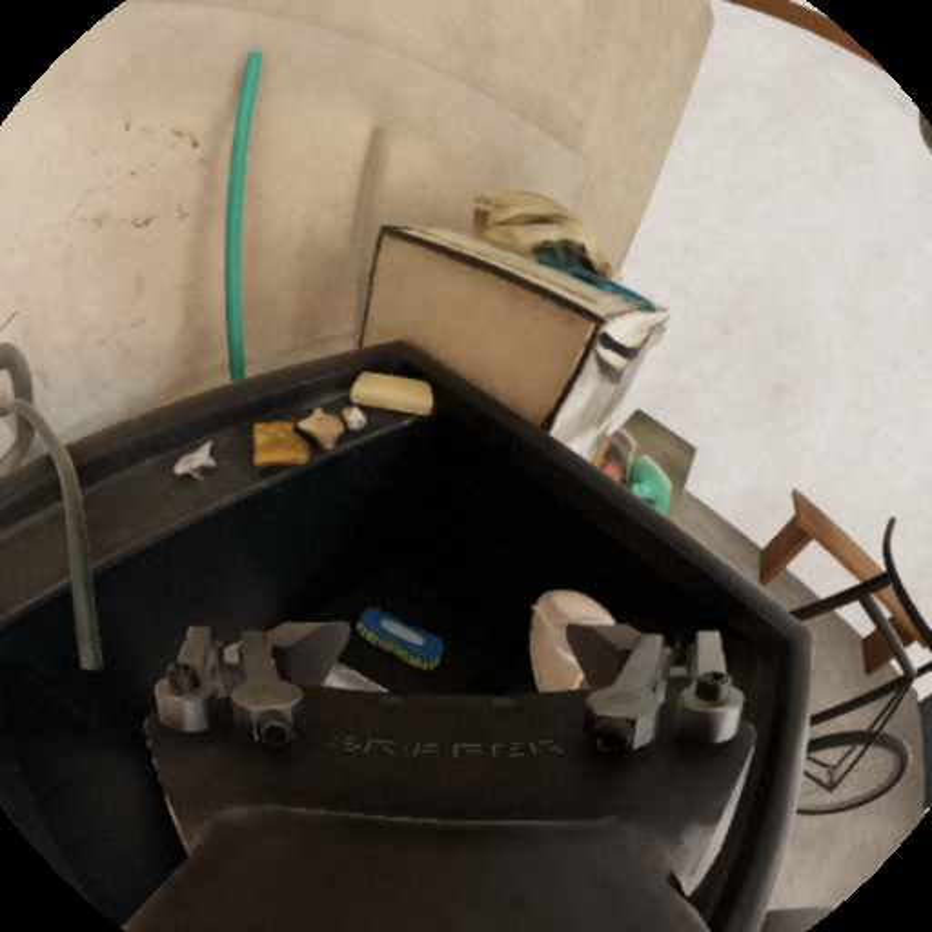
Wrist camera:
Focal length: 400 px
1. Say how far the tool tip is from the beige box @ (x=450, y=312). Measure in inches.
14.8 in
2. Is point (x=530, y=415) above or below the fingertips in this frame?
above
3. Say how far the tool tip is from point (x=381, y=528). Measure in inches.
14.6 in
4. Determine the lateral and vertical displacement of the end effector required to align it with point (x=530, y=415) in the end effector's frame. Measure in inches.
right by 2.9 in / up by 6.3 in
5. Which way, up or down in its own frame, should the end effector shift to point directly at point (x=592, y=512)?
up
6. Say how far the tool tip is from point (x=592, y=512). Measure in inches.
10.1 in
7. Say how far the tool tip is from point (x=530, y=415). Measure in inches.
12.1 in
